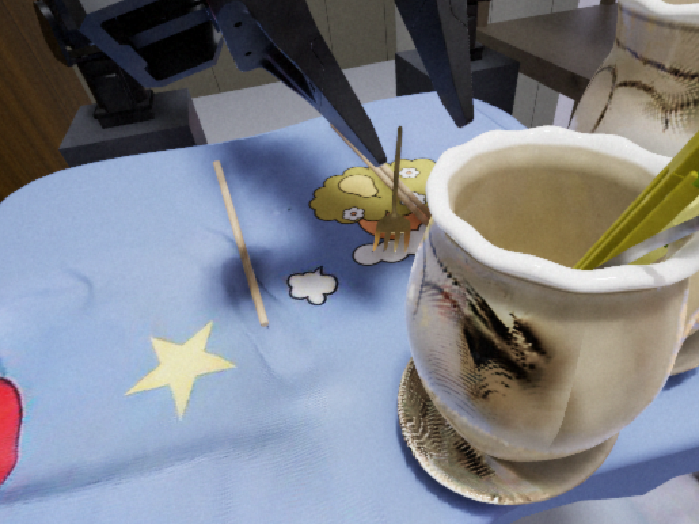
The depth of the gold fork near (388, 228) is 302 mm.
The camera is separated from the single wooden stick near (247, 261) by 286 mm.
Pixel (603, 219) lies at roughly 141 mm from the camera.
The direct distance between pixel (618, 329) and the single wooden stick near (247, 261) works out to 233 mm.
